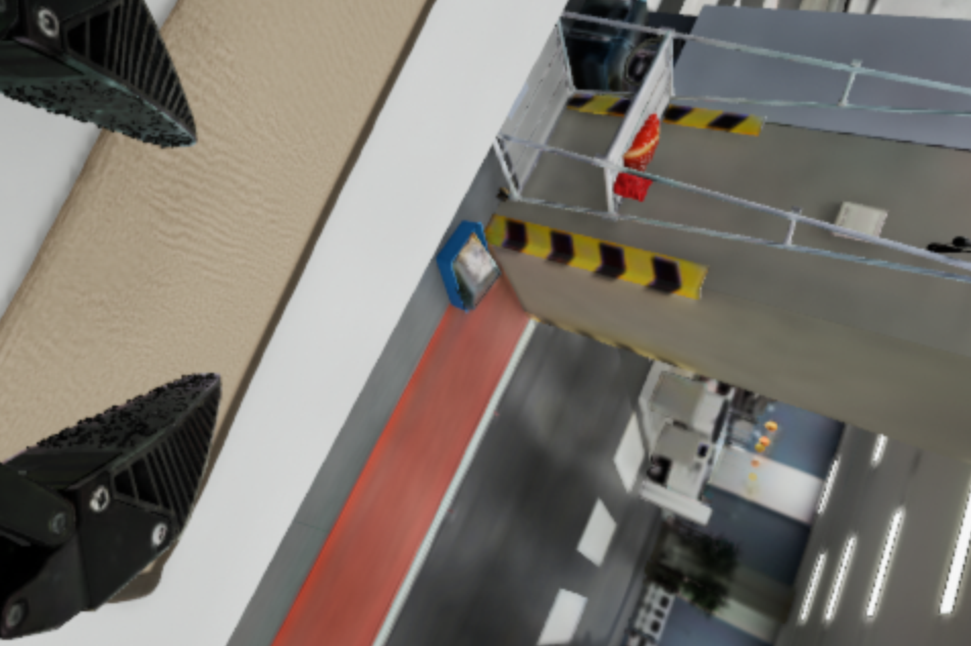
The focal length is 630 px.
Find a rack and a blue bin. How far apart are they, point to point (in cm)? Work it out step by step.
Rack: pixel (529, 143), depth ~ 201.1 cm
Blue bin: pixel (441, 257), depth ~ 215.9 cm
Gap in the image plane ~ 44.6 cm
Depth gap = 215.9 - 201.1 = 14.8 cm
Total distance = sqrt(gap in the image plane**2 + depth gap**2) = sqrt(44.6**2 + 14.8**2) = 47.0 cm
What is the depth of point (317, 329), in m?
0.47
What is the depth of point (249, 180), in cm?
37.4
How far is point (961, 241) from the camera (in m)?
1.48
